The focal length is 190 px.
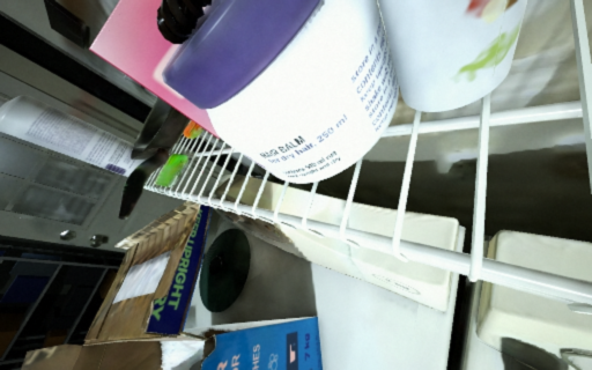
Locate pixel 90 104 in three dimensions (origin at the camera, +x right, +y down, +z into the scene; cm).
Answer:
(-125.3, -49.1, 117.8)

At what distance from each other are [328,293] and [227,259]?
352 millimetres

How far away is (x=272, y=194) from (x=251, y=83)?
35.5cm

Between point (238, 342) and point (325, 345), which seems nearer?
point (238, 342)

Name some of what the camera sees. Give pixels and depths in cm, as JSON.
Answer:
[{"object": "dark green disc", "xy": [224, 288], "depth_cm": 55.4}, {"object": "white jar", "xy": [305, 101], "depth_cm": 7.2}, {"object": "white bottle", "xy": [31, 127], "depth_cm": 33.7}, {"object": "black frying pan", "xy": [154, 130], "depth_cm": 46.9}]

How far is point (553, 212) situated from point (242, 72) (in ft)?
3.167

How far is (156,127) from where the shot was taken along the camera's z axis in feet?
1.548

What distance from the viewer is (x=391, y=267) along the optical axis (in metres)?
0.288

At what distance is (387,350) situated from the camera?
305 millimetres

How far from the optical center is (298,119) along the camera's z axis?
3.01 inches

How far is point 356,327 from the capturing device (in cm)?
34.2

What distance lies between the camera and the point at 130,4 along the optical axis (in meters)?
0.155

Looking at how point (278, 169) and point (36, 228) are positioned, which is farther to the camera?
point (36, 228)

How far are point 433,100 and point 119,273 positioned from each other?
0.544m

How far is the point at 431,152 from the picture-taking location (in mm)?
509

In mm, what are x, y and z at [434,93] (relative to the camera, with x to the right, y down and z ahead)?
(60, -40, 83)

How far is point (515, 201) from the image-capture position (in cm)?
60.2

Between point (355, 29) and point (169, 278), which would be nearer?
point (355, 29)
